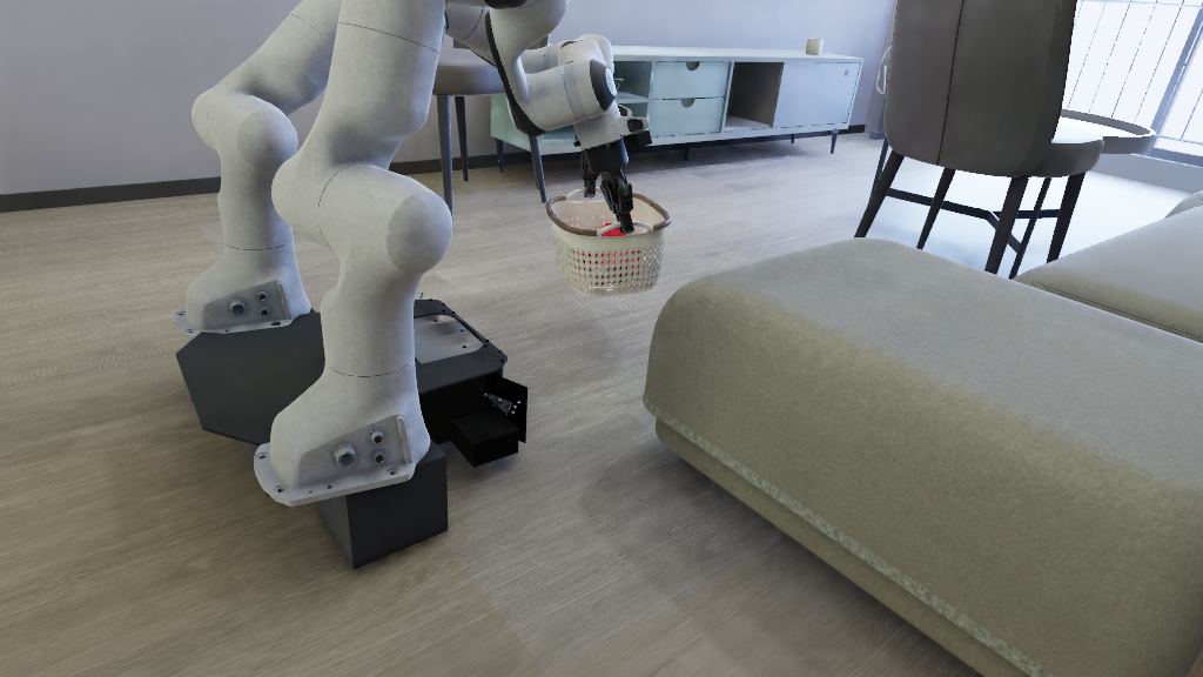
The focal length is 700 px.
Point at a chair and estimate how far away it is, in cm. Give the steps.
Position in the image: (966, 114)
Endpoints: (884, 109), (1101, 149)
Apparent size = sqrt((1101 - 884)**2 + (149 - 109)**2) = 221 px
True size ~ 52.6 cm
Depth = focal length * true size / apparent size = 700 * 52.6 / 221 = 166.6 cm
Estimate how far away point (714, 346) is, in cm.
102.5
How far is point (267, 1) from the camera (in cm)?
225.6
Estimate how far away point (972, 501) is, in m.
0.769
